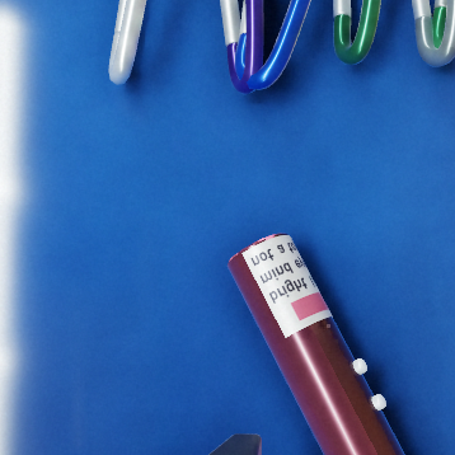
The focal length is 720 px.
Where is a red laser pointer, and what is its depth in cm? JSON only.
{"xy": [301, 345], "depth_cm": 12.3}
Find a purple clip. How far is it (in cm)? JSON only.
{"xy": [252, 13], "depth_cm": 13.3}
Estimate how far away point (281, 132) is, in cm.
14.4
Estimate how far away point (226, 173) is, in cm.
14.2
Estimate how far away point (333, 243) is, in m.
0.140
